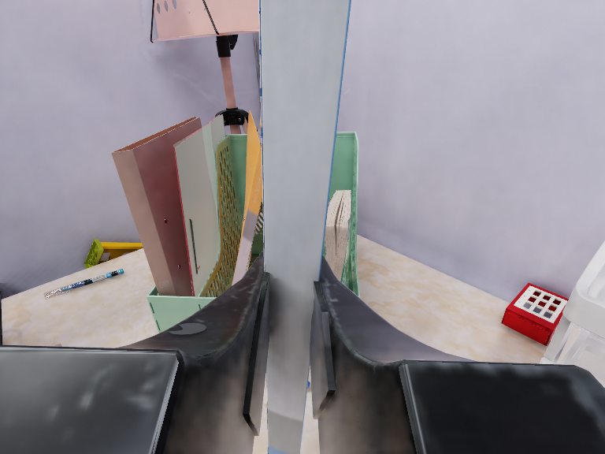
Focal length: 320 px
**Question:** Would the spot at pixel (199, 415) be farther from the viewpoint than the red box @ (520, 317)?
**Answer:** No.

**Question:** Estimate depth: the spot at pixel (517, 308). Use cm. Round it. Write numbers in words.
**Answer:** Fifty-one centimetres.

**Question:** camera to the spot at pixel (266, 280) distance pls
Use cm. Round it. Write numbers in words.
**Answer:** Ten centimetres.

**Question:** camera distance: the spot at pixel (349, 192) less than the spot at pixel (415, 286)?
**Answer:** Yes.

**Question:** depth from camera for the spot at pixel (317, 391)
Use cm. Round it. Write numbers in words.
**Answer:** Ten centimetres.

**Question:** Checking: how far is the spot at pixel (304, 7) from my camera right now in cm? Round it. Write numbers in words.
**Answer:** Seven centimetres.

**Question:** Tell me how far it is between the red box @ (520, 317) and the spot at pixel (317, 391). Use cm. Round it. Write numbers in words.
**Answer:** Fifty-three centimetres.

